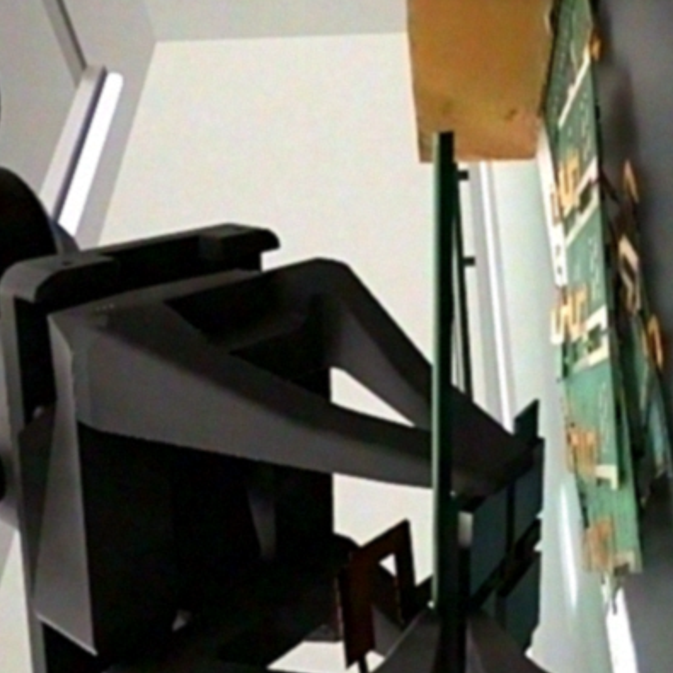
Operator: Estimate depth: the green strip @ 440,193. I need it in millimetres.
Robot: It's about 133 mm away.
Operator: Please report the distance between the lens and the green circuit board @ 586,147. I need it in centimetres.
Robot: The camera is 34.5 cm from the green circuit board @ 586,147.
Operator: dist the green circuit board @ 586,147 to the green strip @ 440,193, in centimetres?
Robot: It's about 23.3 cm.
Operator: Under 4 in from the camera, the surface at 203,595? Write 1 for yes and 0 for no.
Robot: 0
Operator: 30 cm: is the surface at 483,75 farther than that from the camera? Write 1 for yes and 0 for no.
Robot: 1
